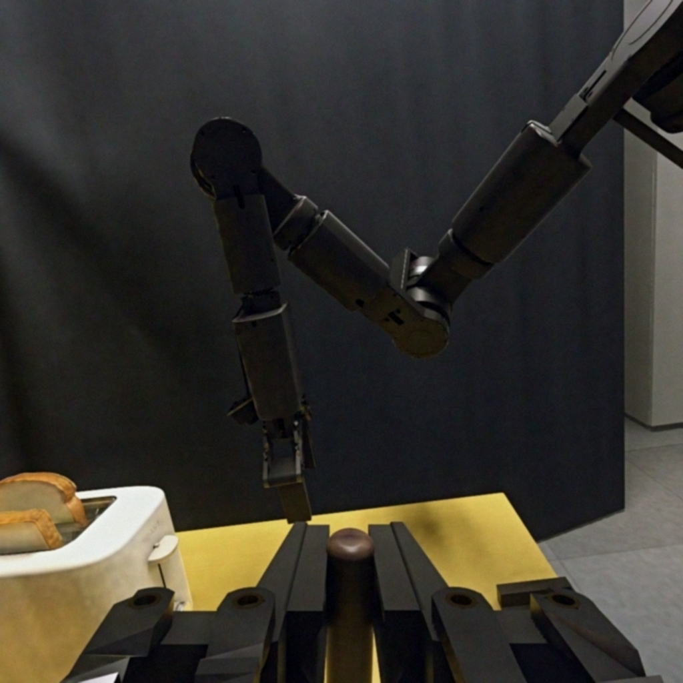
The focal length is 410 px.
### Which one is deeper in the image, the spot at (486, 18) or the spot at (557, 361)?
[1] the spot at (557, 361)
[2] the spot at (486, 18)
[1]

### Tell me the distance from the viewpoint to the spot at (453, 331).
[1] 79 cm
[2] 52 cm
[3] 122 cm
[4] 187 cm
[3]

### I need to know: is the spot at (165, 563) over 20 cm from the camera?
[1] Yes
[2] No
[1]

